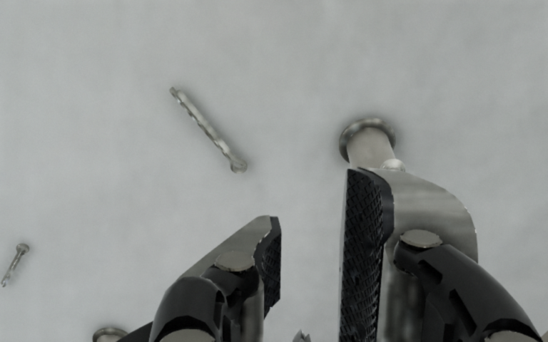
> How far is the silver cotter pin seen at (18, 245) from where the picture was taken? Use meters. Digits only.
0.259
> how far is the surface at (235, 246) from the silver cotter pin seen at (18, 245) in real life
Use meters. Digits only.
0.197
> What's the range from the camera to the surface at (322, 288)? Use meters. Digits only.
0.287
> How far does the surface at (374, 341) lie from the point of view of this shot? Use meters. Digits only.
0.108
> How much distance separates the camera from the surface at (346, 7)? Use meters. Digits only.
0.184
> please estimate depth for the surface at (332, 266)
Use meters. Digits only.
0.275
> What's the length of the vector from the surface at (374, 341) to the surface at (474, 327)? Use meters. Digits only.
0.043
